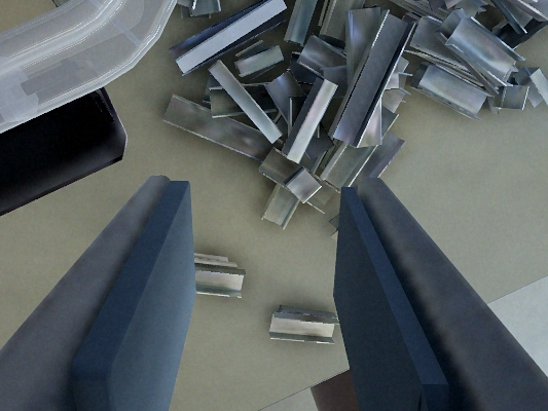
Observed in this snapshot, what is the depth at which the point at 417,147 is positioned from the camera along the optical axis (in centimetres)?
24.6

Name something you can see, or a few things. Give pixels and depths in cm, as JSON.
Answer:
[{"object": "metal strip", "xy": [369, 95], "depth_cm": 20.0}]

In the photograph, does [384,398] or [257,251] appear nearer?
[384,398]

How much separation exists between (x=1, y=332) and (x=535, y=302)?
51.38 inches

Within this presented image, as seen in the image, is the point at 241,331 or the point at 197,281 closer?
the point at 197,281

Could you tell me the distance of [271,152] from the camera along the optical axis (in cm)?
21.9

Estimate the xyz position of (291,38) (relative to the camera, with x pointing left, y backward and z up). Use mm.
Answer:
(-7, -200, 69)

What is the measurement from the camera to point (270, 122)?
203mm

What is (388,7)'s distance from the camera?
0.727 ft

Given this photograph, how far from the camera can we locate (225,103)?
21.5cm

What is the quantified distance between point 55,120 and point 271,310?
16.7cm

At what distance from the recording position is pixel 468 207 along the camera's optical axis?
26.1 cm

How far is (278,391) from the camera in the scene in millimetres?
278

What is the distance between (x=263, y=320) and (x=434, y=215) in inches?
4.23

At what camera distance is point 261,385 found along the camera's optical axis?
274 millimetres

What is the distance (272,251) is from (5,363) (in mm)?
215

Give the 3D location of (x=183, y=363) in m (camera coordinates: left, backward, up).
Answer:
(0.050, -0.261, -0.086)

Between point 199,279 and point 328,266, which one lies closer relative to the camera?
point 199,279
